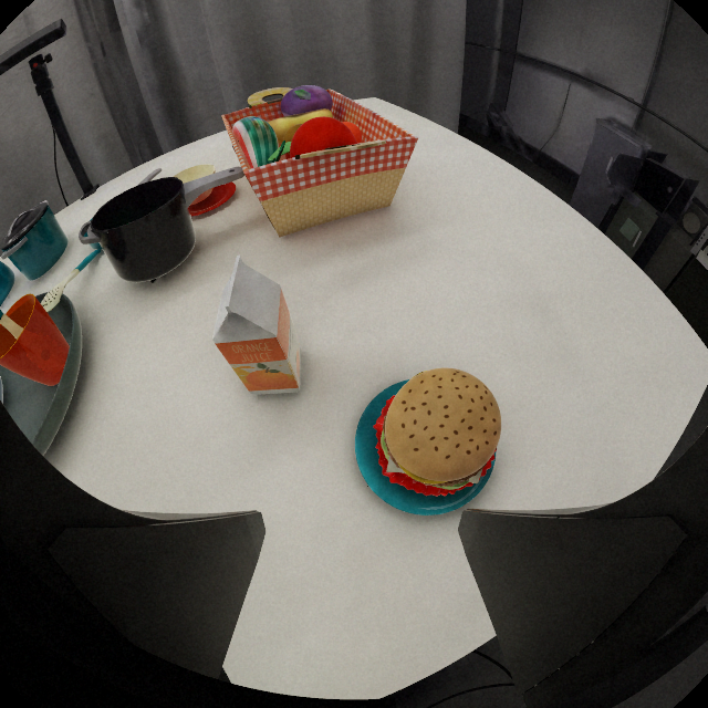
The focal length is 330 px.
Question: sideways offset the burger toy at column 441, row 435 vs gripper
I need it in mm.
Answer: right by 41 mm

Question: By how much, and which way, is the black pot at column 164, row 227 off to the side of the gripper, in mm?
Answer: left by 193 mm

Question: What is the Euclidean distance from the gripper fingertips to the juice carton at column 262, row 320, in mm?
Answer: 119 mm

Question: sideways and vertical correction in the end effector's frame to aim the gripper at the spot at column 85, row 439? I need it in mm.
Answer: left by 250 mm and down by 53 mm

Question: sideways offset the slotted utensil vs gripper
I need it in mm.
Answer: left by 355 mm

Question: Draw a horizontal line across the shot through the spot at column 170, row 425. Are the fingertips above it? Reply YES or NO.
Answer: NO

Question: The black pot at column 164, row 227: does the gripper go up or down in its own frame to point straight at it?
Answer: up

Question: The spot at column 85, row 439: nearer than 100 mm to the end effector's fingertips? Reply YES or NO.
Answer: NO

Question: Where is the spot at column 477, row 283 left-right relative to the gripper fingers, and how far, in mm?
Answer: right by 118 mm

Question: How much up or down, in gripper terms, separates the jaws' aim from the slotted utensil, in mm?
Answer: up by 79 mm

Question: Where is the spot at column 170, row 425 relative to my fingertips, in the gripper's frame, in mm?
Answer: left by 152 mm, down by 36 mm and forward by 121 mm

